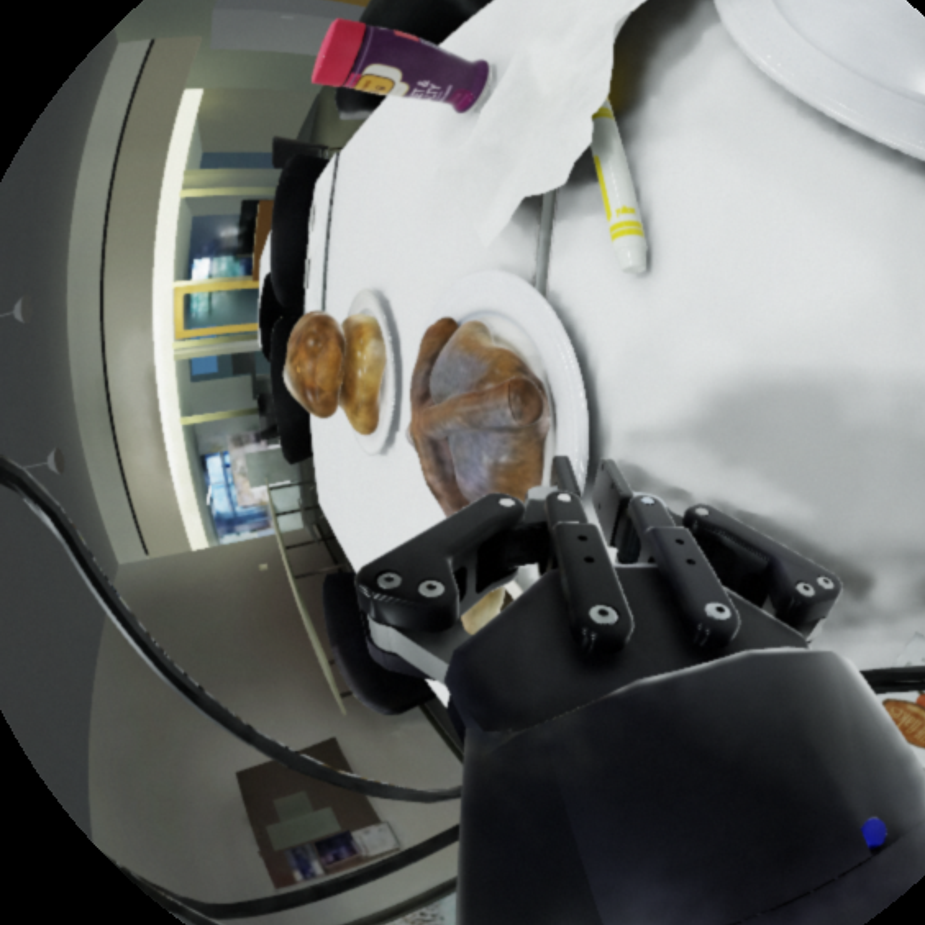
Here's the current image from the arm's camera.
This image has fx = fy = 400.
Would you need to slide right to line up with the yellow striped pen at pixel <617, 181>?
Yep
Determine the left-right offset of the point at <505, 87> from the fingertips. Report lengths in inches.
1.3 in to the left, approximately.
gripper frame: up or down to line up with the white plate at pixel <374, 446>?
It's down.
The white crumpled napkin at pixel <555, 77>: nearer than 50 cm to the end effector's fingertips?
Yep
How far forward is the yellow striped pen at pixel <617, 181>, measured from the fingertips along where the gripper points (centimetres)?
Roughly 1.4 cm ahead of the tips.
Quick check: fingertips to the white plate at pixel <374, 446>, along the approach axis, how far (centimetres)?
The white plate at pixel <374, 446>: 24.1 cm.
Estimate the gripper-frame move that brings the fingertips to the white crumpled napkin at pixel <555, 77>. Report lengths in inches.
Shift 0.3 in to the left, 7.9 in up and 2.0 in forward.
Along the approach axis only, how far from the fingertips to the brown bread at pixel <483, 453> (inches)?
Close to 1.7 in.
